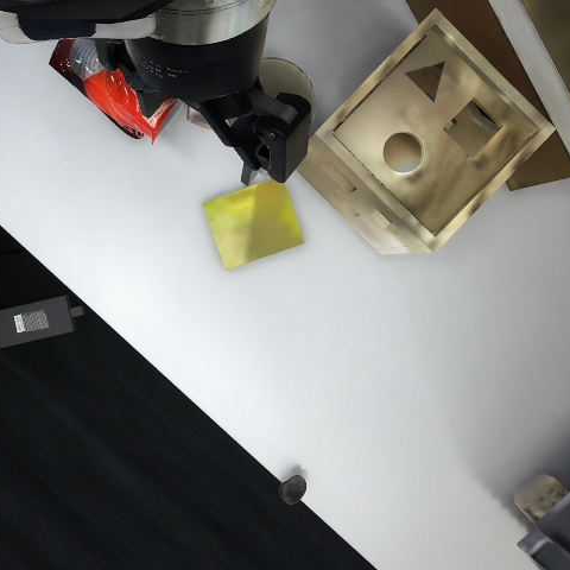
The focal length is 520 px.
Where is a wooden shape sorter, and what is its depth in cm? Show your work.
Location: (458, 170)
Edge pixels: (381, 183), (483, 80)
Size in the image = √((483 − 381)² + (183 − 80)²) = 145 px
Physical size ≈ 11.9 cm
Distance = focal length × physical size / size in the image = 520 × 11.9 / 145 = 42.7 cm
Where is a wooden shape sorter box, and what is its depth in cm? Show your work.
Location: (344, 183)
Edge pixels: (346, 220), (495, 69)
Size in the image = √((495 − 346)² + (220 − 69)²) = 212 px
Physical size ≈ 18.6 cm
Distance = focal length × physical size / size in the image = 520 × 18.6 / 212 = 45.6 cm
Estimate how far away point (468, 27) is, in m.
0.49
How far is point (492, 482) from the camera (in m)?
0.58
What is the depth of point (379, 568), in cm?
58.5
